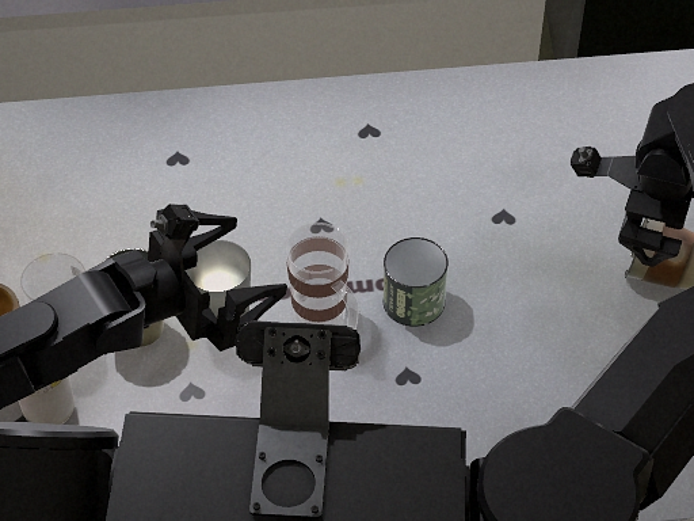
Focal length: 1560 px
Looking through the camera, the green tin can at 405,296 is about 178 cm away.
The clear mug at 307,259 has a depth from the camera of 180 cm.
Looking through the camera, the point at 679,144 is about 157 cm away.
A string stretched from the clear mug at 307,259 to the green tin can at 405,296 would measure 12 cm.
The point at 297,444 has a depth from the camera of 116 cm.
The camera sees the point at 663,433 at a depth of 121 cm.
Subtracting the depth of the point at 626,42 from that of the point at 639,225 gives -114 cm.
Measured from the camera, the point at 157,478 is 115 cm away.
